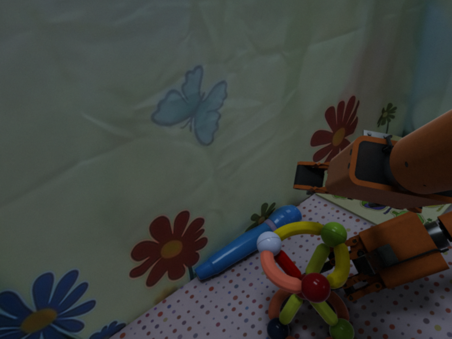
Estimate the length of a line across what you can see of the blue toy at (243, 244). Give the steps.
Physical size: about 24.0 cm
Edges: (197, 275), (298, 208)
Apparent size = sqrt((298 - 197)^2 + (275 - 208)^2) = 121 px
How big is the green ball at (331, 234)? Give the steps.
Physical size: about 3.4 cm
Edges: (321, 238), (345, 229)
Apparent size = sqrt((345 - 321)^2 + (238 - 229)^2) = 26 px
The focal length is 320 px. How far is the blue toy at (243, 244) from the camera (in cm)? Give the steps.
Distance from the camera = focal length * physical size / apparent size = 320 * 24.0 / 121 = 63.5 cm
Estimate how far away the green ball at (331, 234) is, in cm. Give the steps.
Distance from the camera = focal length * physical size / apparent size = 320 * 3.4 / 26 = 41.8 cm
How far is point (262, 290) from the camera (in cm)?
58.0
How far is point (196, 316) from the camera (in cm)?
56.7
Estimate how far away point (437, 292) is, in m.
0.511
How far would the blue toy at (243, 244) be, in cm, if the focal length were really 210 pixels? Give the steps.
Distance from the camera = focal length * physical size / apparent size = 210 * 24.0 / 121 = 41.7 cm
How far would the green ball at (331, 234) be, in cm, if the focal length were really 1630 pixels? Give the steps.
Distance from the camera = focal length * physical size / apparent size = 1630 * 3.4 / 26 = 213.2 cm
